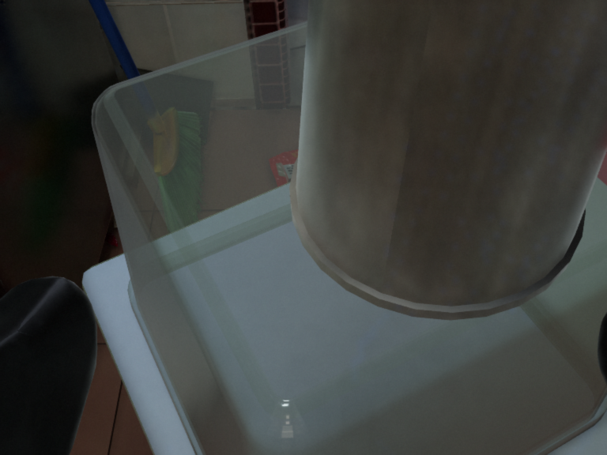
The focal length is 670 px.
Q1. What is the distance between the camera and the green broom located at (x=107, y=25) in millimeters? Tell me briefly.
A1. 1006 millimeters from the camera.

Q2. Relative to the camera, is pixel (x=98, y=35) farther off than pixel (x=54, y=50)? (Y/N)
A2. Y

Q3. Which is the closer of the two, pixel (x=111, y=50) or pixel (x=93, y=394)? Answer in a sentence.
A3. The closer one is pixel (x=93, y=394).

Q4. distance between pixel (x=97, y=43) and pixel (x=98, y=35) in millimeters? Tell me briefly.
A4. Just about 20 millimeters.

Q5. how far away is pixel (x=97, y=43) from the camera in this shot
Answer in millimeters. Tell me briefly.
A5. 1221 millimeters from the camera.

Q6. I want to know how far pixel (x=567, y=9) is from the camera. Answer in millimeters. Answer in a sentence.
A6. It's 113 millimeters away.

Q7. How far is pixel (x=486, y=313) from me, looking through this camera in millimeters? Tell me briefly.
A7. Roughly 178 millimeters.

